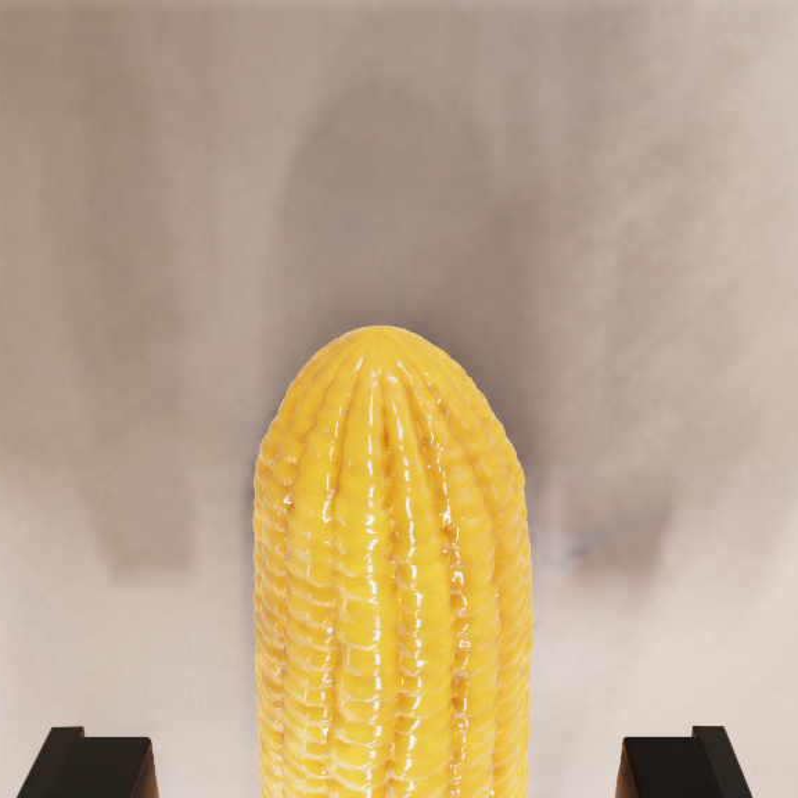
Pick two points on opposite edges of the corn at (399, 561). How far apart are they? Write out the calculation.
Real span: about 3.9 cm
Edges: (255, 561), (530, 561)
Span in the image = 530 - 255 = 275 px
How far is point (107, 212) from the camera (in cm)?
14.6
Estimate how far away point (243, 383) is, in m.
0.162
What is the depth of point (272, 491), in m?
0.133
